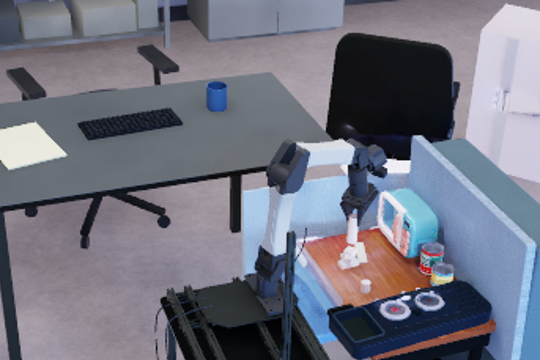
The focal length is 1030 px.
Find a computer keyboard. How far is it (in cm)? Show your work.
Pixel: (122, 124)
Endpoints: (82, 131), (176, 115)
Apparent span = sqrt((176 - 82)^2 + (131 - 115)^2) = 95 px
Real span ≈ 35.3 cm
Distance from the camera = focal length * real span / apparent span = 1030 * 35.3 / 95 = 382.7 cm
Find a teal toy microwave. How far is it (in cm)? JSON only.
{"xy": [416, 222], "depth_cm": 317.3}
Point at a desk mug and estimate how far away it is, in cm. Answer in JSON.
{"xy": [214, 99], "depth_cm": 393.8}
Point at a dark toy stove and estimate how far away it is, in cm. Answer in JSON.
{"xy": [408, 324], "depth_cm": 290.0}
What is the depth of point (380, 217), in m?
3.36
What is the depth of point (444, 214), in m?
3.19
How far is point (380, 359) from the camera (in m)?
2.87
